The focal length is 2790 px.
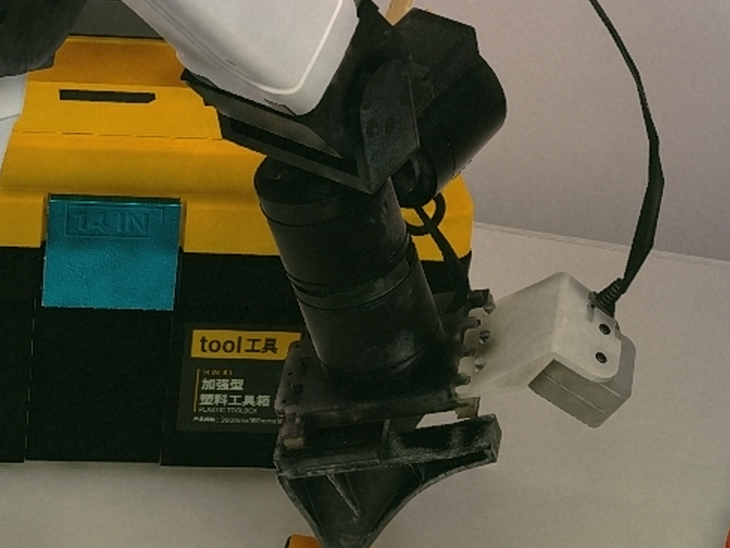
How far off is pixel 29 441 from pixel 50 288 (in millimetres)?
98

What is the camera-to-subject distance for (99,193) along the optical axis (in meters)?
1.343

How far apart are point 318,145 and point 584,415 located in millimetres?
181

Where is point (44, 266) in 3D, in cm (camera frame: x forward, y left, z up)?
(135.0, 15.5, 0.4)

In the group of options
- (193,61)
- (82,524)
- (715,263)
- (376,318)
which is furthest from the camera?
(715,263)

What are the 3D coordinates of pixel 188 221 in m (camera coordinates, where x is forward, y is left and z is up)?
(1.346, 0.085, 0.025)

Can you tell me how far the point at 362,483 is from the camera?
126.8 centimetres

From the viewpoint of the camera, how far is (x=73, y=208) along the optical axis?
1.335 m

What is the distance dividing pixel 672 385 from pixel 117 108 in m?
0.380

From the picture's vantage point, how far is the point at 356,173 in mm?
1159

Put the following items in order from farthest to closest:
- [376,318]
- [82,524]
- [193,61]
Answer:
1. [82,524]
2. [376,318]
3. [193,61]

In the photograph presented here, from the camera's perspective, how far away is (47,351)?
1386mm

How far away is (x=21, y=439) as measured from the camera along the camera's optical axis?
1.403 metres

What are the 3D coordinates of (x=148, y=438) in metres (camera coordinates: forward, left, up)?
(1.418, 0.110, -0.083)

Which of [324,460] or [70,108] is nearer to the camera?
[324,460]

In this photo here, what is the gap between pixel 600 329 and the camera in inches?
48.35

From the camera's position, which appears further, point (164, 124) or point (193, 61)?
point (164, 124)

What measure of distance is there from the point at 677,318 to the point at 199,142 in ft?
1.356

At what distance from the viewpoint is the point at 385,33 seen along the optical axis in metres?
1.139

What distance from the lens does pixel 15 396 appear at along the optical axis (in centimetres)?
139.1

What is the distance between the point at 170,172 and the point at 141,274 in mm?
52

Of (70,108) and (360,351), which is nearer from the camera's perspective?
(360,351)

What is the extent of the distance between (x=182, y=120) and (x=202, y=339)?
0.110m
